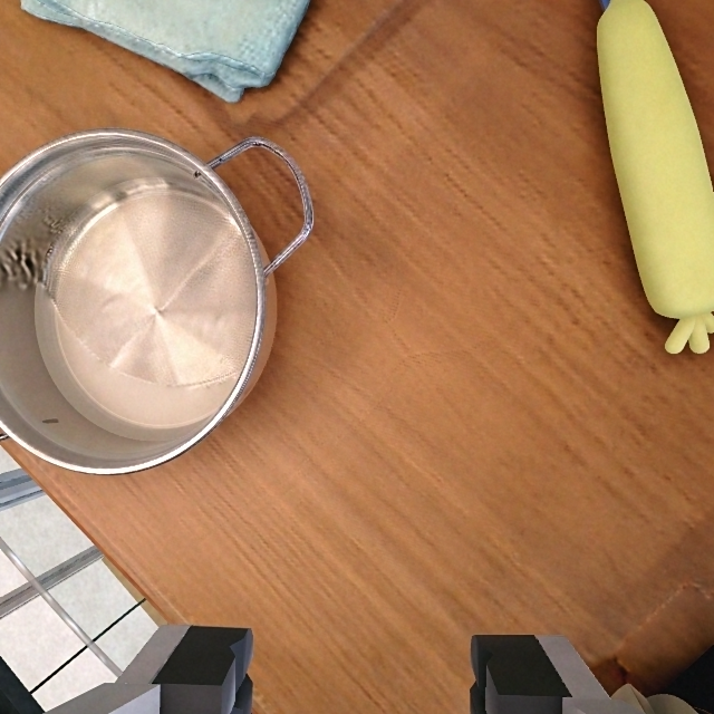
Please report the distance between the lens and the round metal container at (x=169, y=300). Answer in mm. 168 mm.
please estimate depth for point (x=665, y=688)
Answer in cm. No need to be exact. 14 cm.
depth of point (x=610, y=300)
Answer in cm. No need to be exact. 15 cm.
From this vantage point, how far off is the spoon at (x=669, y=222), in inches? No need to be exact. 5 in.
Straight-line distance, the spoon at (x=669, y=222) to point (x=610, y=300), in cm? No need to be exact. 3 cm.
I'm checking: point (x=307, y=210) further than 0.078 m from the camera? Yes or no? Yes.
